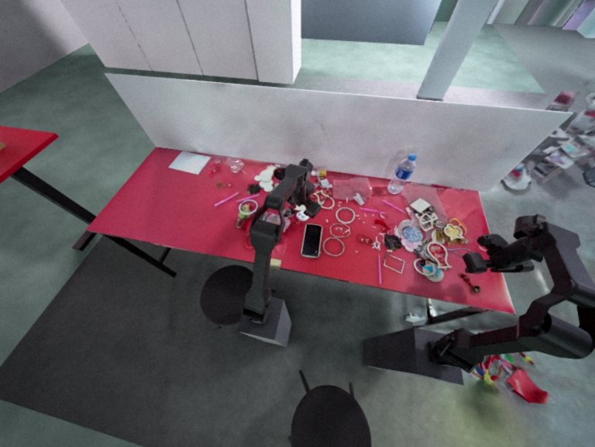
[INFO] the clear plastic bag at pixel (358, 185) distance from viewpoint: 109.4 centimeters
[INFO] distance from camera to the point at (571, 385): 122.7 centimeters
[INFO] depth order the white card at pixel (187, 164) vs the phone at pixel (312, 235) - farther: The white card
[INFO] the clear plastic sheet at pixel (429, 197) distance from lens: 105.7 centimeters
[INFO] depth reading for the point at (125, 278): 160.9 centimeters
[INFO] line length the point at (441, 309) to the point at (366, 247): 100.0 centimeters
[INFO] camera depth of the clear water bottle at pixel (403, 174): 94.5 centimeters
